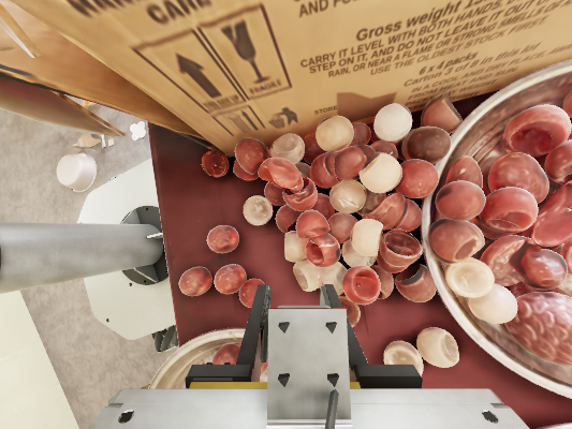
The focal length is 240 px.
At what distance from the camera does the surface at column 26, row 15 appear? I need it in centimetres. It's 15.8 centimetres away.
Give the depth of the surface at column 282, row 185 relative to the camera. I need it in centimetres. About 20.4 centimetres.
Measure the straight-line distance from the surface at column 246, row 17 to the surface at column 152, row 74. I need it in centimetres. Best guess: 6.6 centimetres.
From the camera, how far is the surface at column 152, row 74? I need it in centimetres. Close to 14.2 centimetres.
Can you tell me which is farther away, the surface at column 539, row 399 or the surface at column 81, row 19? The surface at column 539, row 399 is the farther one.
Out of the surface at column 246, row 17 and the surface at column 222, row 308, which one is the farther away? The surface at column 222, row 308 is further away.
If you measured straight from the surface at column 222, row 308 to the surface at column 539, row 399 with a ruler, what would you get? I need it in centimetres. About 29.7 centimetres, straight-line.
